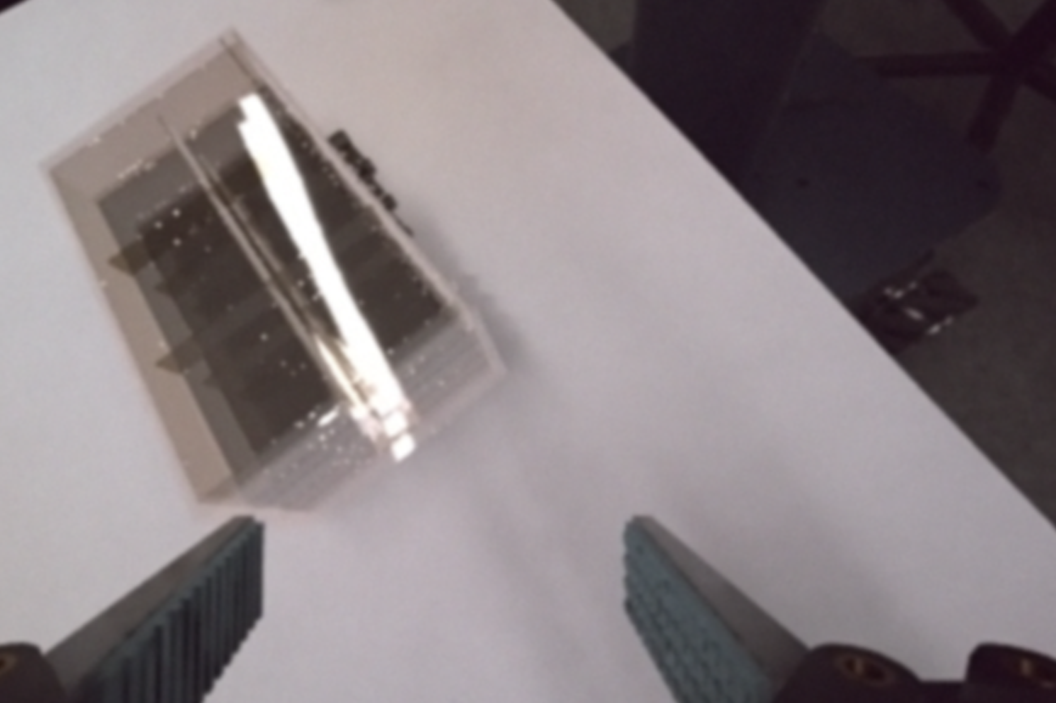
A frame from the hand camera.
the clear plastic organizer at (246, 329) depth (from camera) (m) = 0.23
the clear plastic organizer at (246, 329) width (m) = 0.13
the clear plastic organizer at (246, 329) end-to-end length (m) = 0.24
